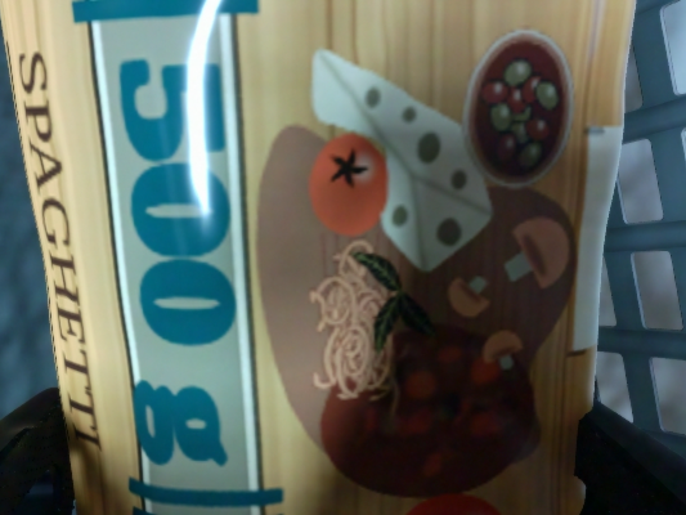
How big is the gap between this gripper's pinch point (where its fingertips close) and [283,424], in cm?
2.4

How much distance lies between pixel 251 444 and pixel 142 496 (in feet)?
0.06

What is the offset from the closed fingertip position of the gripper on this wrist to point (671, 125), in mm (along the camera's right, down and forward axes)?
(105, -69, 73)

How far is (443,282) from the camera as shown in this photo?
0.07 meters

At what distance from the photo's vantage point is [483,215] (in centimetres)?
7.0

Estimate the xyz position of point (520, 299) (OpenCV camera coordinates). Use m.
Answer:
(0.023, 0.006, 0.073)

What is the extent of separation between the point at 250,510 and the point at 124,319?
0.03 metres

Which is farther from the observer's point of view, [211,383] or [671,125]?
[671,125]

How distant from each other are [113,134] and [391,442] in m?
0.05

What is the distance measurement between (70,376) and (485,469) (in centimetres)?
6.2

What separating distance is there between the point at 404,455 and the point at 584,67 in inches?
2.18

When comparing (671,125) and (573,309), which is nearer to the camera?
(573,309)

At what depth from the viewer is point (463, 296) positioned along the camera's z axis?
7.2 centimetres

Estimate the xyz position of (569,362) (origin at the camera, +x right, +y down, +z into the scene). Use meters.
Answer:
(0.031, 0.015, 0.077)

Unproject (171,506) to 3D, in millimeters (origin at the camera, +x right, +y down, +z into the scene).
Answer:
(-24, 35, 75)

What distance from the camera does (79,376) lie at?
78 millimetres

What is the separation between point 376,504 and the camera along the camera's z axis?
0.08m

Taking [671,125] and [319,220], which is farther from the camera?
[671,125]

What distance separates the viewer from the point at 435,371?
7.3 cm

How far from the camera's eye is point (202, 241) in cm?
6.5

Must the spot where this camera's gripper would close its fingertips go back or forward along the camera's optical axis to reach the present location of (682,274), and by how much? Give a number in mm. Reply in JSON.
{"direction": "forward", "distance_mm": 80}

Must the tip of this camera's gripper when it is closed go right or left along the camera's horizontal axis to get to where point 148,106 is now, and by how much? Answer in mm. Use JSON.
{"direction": "left", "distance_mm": 17}

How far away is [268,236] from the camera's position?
66 millimetres

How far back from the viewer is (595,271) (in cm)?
7.6
